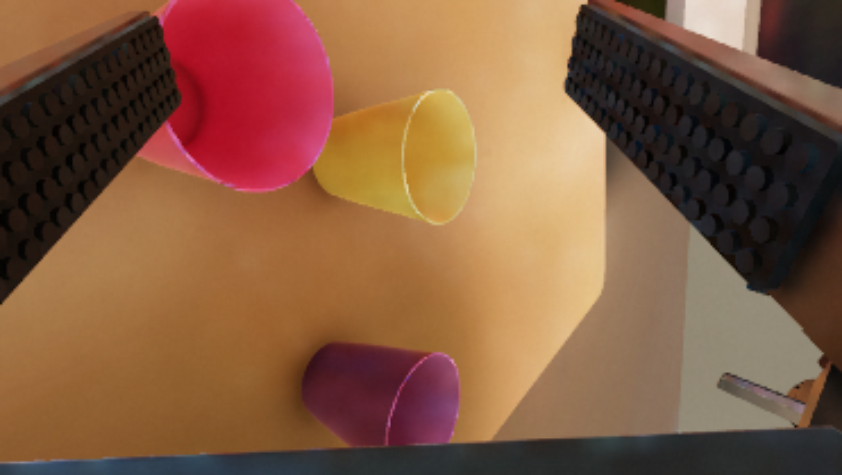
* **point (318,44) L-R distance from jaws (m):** 0.02 left
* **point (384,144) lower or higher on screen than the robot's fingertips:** lower
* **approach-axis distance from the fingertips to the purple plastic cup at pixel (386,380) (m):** 0.04
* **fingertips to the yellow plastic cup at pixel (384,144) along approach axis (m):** 0.10
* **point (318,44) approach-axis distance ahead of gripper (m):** 0.07
